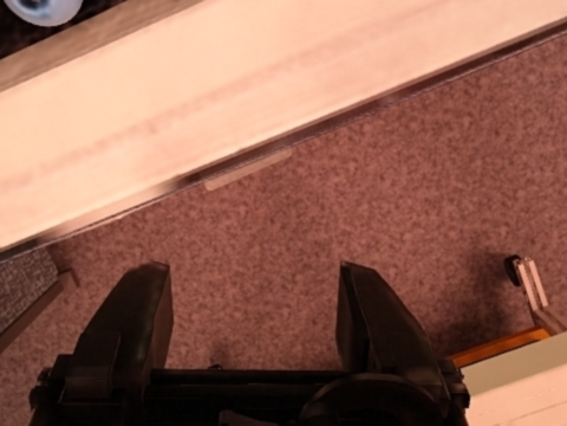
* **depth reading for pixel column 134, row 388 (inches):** 5.3
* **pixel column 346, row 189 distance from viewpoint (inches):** 33.4
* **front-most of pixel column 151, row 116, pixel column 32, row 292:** pixel column 151, row 116
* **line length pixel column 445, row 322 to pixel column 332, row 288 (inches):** 6.6
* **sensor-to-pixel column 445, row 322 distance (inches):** 35.1
